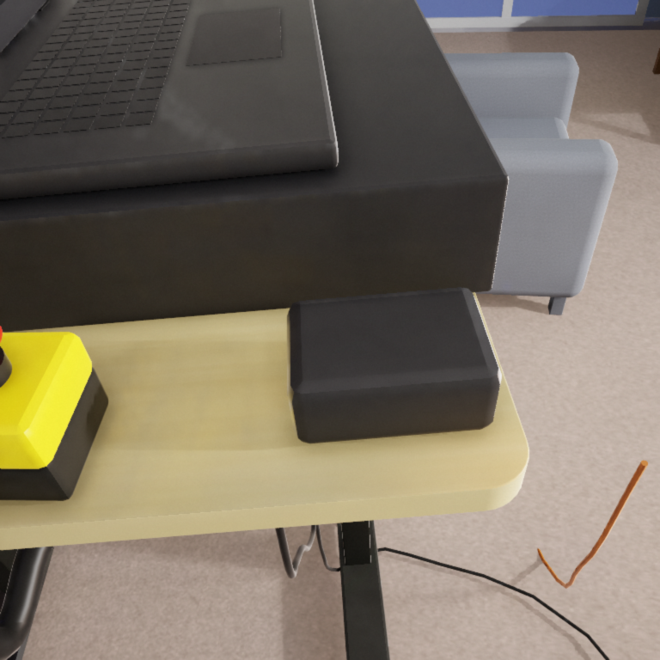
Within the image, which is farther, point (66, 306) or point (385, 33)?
point (385, 33)

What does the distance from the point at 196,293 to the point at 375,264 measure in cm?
11.4

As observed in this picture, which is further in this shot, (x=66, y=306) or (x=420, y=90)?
(x=420, y=90)

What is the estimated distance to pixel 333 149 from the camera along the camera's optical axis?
0.346m

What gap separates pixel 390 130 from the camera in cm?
38.8

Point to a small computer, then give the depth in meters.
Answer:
(406, 359), 0.298 meters

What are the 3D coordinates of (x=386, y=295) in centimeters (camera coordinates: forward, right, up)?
(33.5, 3.1, 1.9)

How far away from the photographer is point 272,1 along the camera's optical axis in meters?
0.543

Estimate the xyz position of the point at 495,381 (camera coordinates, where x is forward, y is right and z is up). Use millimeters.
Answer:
(291, 79, -25)

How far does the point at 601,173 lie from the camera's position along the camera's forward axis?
1.573 meters

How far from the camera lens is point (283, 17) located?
19.99 inches

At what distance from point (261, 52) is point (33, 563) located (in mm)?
411

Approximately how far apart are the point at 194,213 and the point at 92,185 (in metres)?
0.063

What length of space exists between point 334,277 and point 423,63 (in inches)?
7.93

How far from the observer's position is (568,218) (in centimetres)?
167.4

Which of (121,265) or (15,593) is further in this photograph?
(15,593)

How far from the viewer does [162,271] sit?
1.215 feet

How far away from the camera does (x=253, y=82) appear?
413 millimetres
